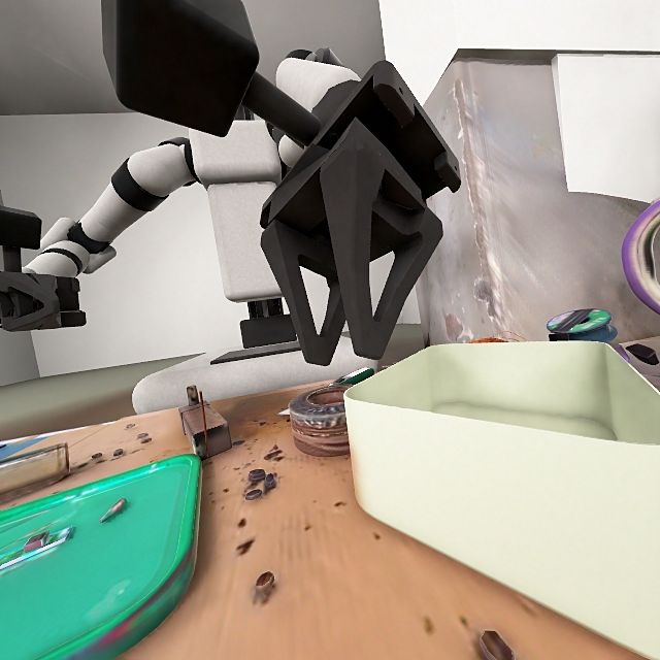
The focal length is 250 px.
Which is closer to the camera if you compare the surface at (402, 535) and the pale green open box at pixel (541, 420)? I'd say the surface at (402, 535).
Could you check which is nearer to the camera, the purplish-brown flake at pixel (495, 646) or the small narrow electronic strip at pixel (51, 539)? The purplish-brown flake, I think.
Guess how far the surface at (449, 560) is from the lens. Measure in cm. That's 11.1 cm.
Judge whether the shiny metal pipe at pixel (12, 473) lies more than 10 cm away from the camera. yes
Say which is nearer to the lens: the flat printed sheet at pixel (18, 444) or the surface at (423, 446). It looks like the surface at (423, 446) is nearer.
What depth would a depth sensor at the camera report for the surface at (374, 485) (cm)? Roughly 13.2 cm from the viewpoint.
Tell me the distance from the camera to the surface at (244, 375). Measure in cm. 45.5 cm.
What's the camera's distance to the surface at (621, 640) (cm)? It's roughly 7.6 cm from the lens.
